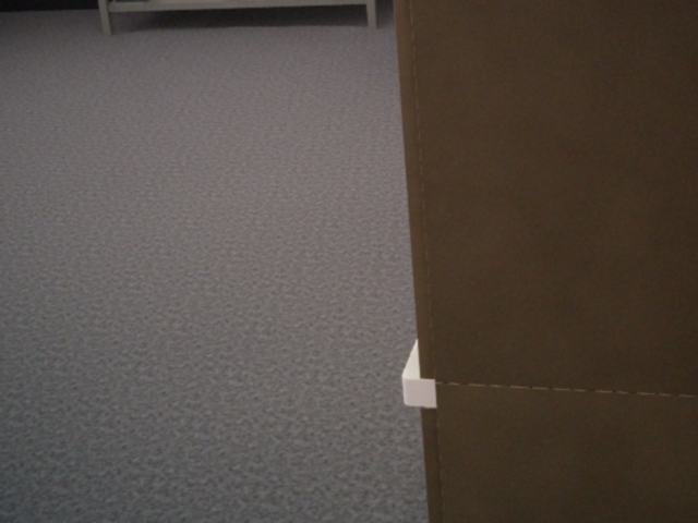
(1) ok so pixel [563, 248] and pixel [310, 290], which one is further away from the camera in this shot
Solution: pixel [310, 290]
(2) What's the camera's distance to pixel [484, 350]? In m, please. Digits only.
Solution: 0.6
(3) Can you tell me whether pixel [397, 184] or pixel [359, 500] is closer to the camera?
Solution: pixel [359, 500]
